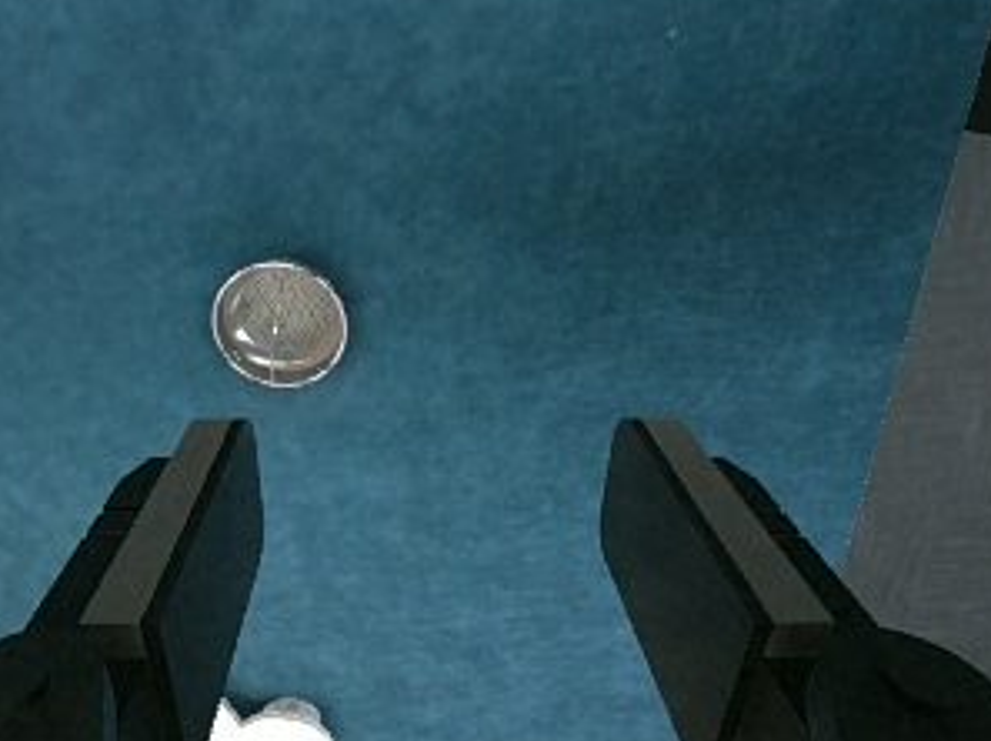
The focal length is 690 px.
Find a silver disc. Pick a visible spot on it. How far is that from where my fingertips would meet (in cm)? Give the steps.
Where the fingertips would meet: pixel (435, 496), depth ≈ 9.0 cm
Silver disc: pixel (295, 322), depth ≈ 27.6 cm
Ahead = object depth − fingertip depth = 27.6 − 9.0 = 18.6 cm
Right of the fingertips ≈ -4.6 cm
Down from the fingertips ≈ -4.3 cm
Distance = √(ahead² + right² + down²) = √(18.6² + (-4.6)² + (-4.3)²) = 19.6 cm
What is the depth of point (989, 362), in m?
1.104
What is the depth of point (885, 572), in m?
1.314
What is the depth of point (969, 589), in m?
1.334
